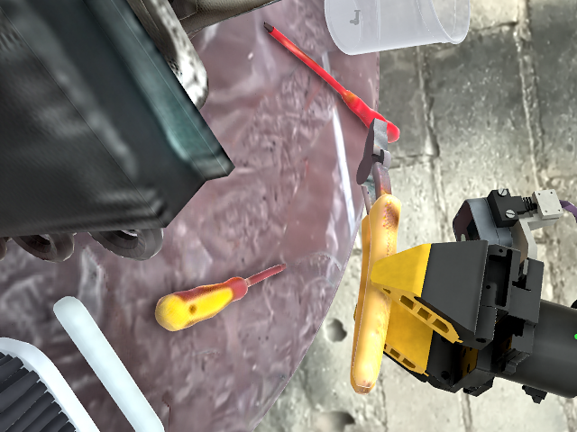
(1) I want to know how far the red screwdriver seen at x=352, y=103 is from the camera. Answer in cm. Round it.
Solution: around 67 centimeters
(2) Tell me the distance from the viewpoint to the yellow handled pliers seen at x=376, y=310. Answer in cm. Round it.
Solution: around 36 centimeters
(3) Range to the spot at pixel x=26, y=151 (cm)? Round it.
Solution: around 15 centimeters
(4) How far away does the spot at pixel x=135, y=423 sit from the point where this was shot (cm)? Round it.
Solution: around 38 centimeters
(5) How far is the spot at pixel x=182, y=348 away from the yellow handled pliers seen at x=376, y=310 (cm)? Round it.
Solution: around 17 centimeters
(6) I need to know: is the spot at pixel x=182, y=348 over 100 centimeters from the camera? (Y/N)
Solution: N
